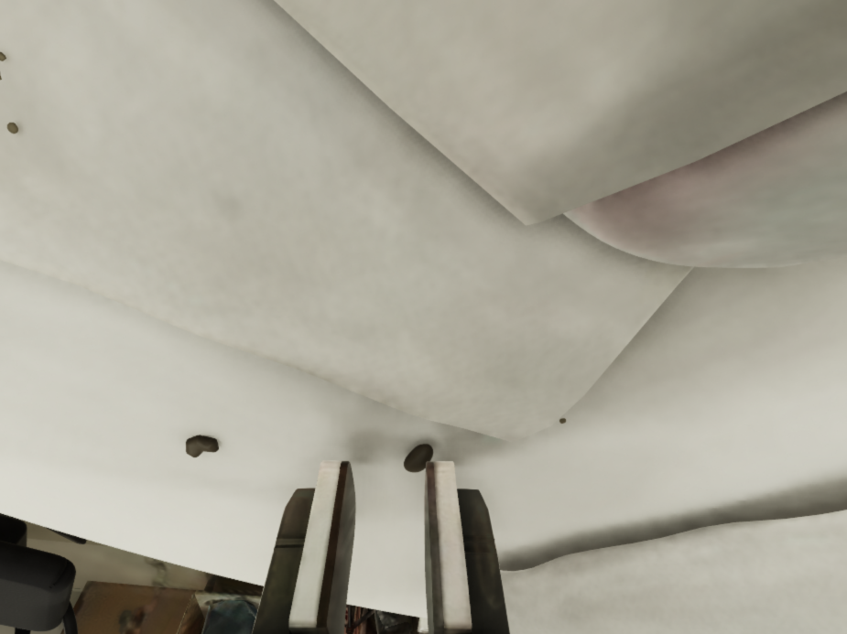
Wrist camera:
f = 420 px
- remaining stroke from the jaw tips to point (x=732, y=468): 0.7 centimeters.
- point (x=738, y=381) horizontal offset from tool tip: Right 7.8 centimeters.
- end effector to point (x=738, y=381) axial: 0.7 centimeters.
- end effector lateral offset to point (x=732, y=468): Right 9.2 centimeters.
